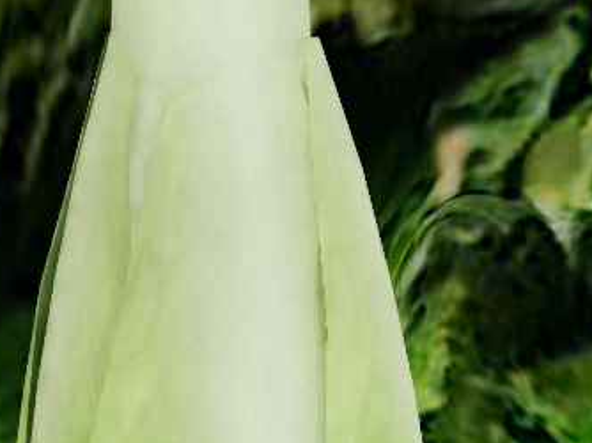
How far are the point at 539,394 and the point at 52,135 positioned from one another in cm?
15.3

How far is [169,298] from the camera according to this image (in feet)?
0.30

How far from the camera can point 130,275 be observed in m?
0.09

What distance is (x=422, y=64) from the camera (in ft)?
0.61

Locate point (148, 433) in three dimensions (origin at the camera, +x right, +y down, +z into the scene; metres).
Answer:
(-0.020, 0.028, 0.091)

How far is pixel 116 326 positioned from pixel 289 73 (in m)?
0.04

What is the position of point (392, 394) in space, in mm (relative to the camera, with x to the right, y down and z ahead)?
(15, 26, 105)

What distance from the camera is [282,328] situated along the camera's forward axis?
3.61 inches

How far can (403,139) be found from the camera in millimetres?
183

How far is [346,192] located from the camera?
3.93 inches

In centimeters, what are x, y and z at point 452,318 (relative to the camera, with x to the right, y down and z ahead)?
(5.1, 3.2, 23.2)

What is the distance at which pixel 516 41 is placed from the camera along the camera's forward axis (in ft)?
0.58

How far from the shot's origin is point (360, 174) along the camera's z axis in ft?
0.34

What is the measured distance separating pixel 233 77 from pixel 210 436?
0.05 meters

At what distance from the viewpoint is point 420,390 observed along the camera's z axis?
0.23 meters

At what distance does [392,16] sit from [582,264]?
0.09 meters

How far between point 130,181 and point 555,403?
15.7cm
